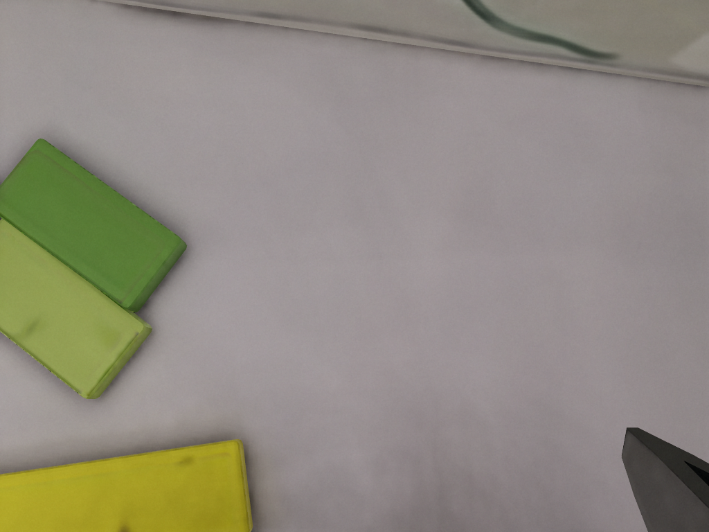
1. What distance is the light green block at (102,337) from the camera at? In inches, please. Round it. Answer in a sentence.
The estimated depth of the light green block at (102,337) from the camera is 10 inches.
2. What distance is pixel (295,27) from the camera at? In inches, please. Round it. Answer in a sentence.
The estimated depth of pixel (295,27) from the camera is 12 inches.
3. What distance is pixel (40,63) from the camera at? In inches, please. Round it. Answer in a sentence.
The estimated depth of pixel (40,63) from the camera is 12 inches.
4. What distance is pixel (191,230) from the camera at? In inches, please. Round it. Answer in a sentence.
The estimated depth of pixel (191,230) from the camera is 11 inches.
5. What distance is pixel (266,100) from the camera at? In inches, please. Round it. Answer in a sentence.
The estimated depth of pixel (266,100) from the camera is 12 inches.
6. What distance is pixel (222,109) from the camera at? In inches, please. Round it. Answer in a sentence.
The estimated depth of pixel (222,109) from the camera is 11 inches.
